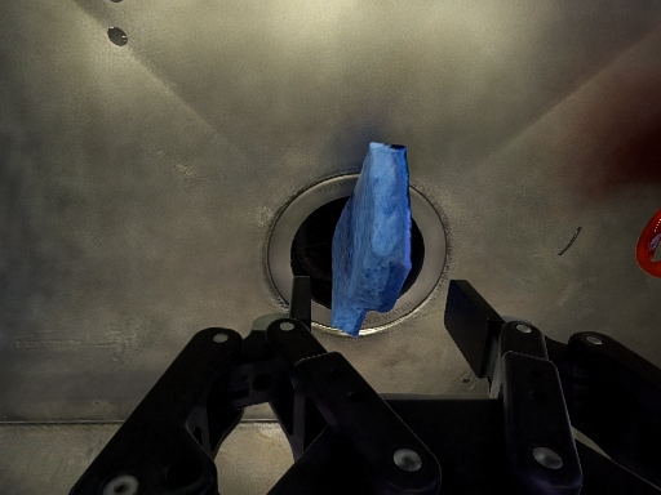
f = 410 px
What's the distance from my viewpoint to the blue sponge at 371,253? Say it as you would aloud.

Seven inches

What's the distance from my viewpoint to pixel 18,85? Say it as you would aloud.

Eight inches

What's the distance from my viewpoint to pixel 331,114? Say it as you would aloud.

Nine inches

What's the distance from my viewpoint to pixel 528,360? Say it as you would aloud.

Four inches

What's the distance from my viewpoint to pixel 225,299? Say it as you would aloud.

Eleven inches

What's the distance from my viewpoint to pixel 568,57? Say it as you would aloud.

Eight inches

From the camera, how far is pixel 350,262? Say it as you would aloud.

Eight inches

